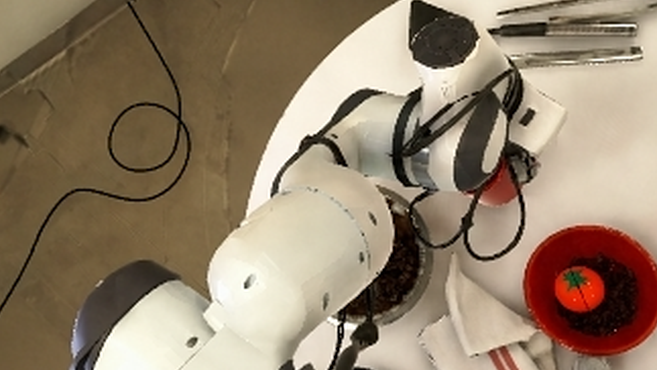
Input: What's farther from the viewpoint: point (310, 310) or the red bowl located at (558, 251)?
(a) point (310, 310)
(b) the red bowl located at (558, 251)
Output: b
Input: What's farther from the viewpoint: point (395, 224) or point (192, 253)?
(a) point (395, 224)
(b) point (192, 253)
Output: b
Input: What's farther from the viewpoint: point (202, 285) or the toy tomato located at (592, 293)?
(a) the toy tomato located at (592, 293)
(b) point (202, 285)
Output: b
